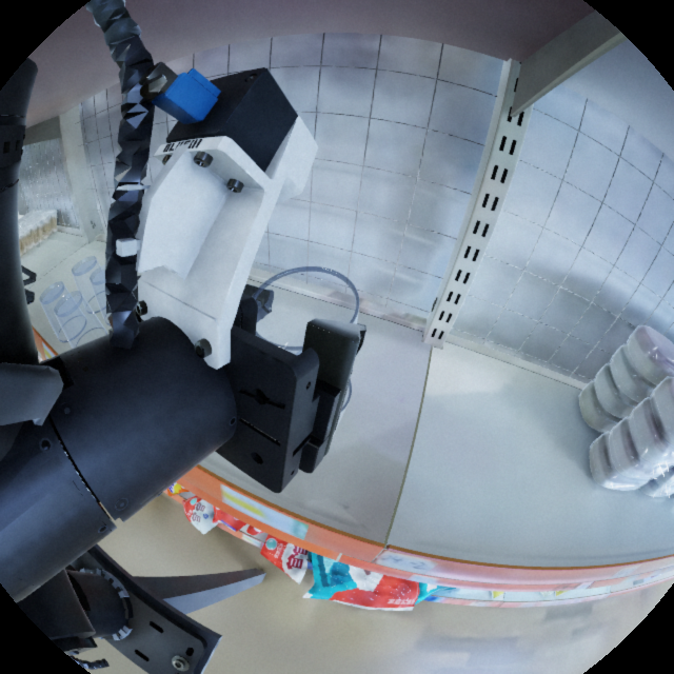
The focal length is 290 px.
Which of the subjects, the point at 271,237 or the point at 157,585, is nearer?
the point at 157,585

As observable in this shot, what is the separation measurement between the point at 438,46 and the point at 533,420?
1.622 feet

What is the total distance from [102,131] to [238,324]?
76.3cm

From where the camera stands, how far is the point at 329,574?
2.323 feet

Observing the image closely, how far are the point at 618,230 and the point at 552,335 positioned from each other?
213 mm

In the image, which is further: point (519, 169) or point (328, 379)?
point (519, 169)

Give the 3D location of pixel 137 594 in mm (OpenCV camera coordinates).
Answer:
(-177, 228, 135)

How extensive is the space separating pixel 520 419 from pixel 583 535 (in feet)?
0.630

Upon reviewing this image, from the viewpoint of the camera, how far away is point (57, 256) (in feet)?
1.700

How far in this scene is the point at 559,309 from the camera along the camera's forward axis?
36.0 centimetres

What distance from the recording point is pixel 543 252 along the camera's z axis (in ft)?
1.048

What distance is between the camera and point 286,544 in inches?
31.72

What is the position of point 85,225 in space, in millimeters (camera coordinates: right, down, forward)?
(-682, -302, 528)

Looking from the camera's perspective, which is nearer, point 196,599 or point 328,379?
point 328,379

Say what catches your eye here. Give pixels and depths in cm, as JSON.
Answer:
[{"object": "packaged bag", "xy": [203, 522], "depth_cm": 81.8}]

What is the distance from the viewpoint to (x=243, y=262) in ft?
0.259

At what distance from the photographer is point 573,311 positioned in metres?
0.350

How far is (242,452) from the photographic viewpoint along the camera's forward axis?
0.102m
